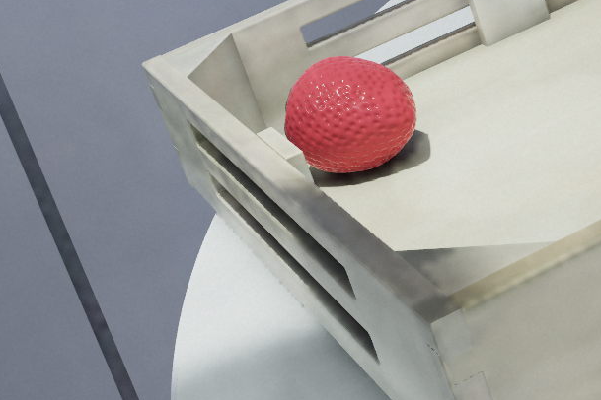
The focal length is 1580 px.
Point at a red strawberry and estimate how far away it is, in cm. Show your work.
Location: (361, 117)
Edges: (286, 114), (416, 114)
Span in the image = 416 − 286 = 130 px
Real span ≈ 4.6 cm
Distance = focal length × real span ÷ span in the image = 1580 × 4.6 ÷ 130 = 55.9 cm
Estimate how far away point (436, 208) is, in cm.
51.9
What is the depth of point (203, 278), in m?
0.54
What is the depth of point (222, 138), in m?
0.51
